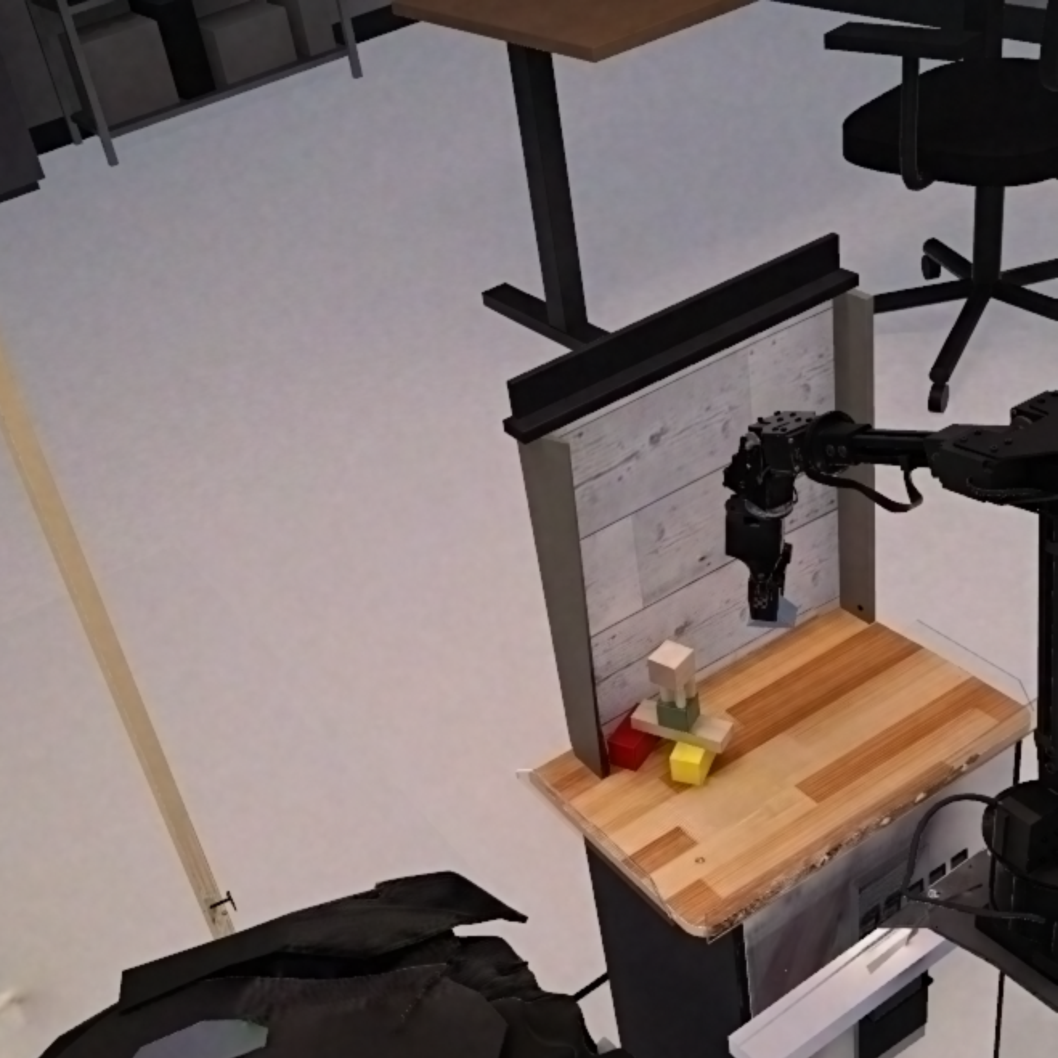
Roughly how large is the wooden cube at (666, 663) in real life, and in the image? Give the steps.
Physical size ≈ 4.5 cm
Opposite edges: (648, 656), (694, 674)
Size in pixels = √((694 − 648)² + (674 − 656)²) = 49 px
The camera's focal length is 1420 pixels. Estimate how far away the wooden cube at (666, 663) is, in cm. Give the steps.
Distance from the camera = focal length × physical size ÷ size in pixels = 1420 × 4.5 ÷ 49 = 130.4 cm
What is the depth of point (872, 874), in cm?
127.0
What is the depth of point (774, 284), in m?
1.213
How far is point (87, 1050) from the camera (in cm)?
120.9
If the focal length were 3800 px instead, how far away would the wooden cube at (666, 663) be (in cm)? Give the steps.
Distance from the camera = focal length × physical size ÷ size in pixels = 3800 × 4.5 ÷ 49 = 349.0 cm
